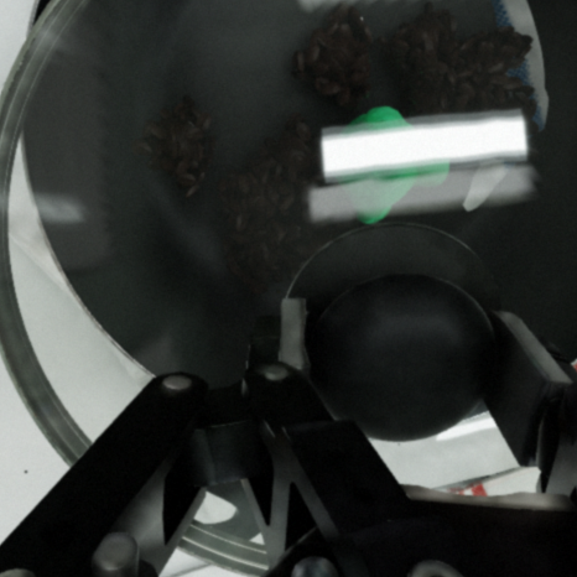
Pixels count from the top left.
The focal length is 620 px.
[request] i need the depth for point <86, 510>
[reply] approximately 0.084 m
[request] How much distance lies between point <451, 344> and point <435, 322>, point to point?
[reply] approximately 0.007 m
[request] If I'm looking through this camera, how far away is point <440, 562>?
[reply] approximately 0.070 m
[request] Between point <435, 322> and point <17, 503>, which is at greater depth?
[reply] point <17, 503>
[request] Give the depth of point <451, 344> relative to the camera.
[reply] approximately 0.144 m
